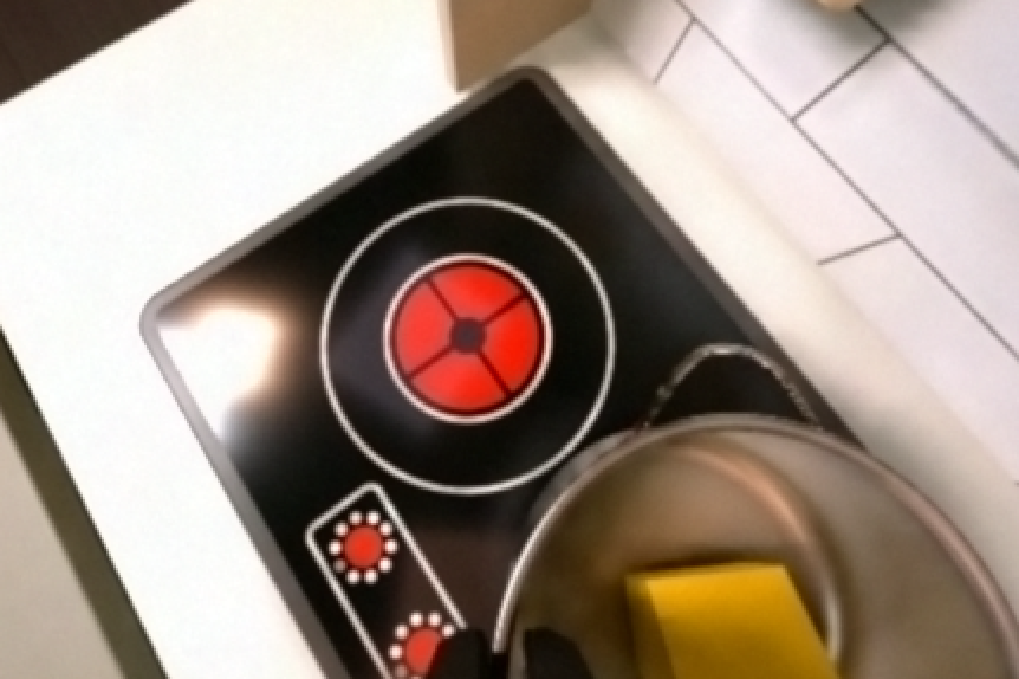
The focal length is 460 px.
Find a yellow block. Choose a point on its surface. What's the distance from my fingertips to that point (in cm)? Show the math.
Where the fingertips would meet: at (503, 660), depth ≈ 11.0 cm
Yellow block: at (712, 673), depth ≈ 11.2 cm
Ahead = object depth - fingertip depth = 11.2 - 11.0 = 0.2 cm
Right of the fingertips ≈ 5.1 cm
Down from the fingertips ≈ 0.4 cm
Straight-line distance = sqrt(ahead^2 + right^2 + down^2) = sqrt(0.2^2 + 5.1^2 + 0.4^2) = 5.1 cm
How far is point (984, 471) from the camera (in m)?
0.16
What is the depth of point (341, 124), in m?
0.19
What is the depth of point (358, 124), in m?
0.19
